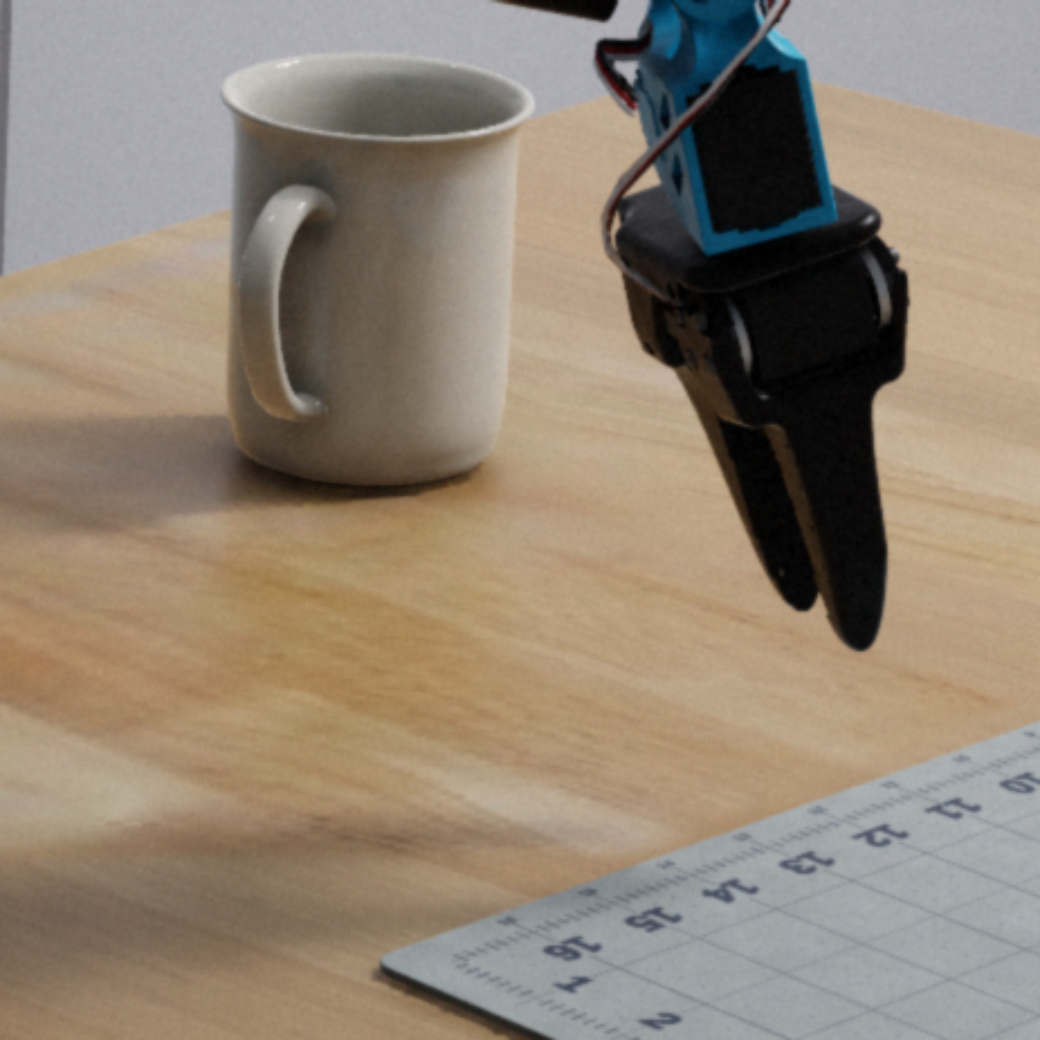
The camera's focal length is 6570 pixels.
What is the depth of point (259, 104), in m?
1.716
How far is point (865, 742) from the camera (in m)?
1.554
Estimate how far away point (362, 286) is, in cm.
167.9
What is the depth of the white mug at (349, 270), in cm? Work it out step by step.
Physical size ≈ 7.3 cm
Edge pixels: (229, 270), (512, 270)
Size in the image = 512 − 229 = 283 px
Depth = focal length × physical size / size in the image = 6570 × 7.3 / 283 = 169.5 cm
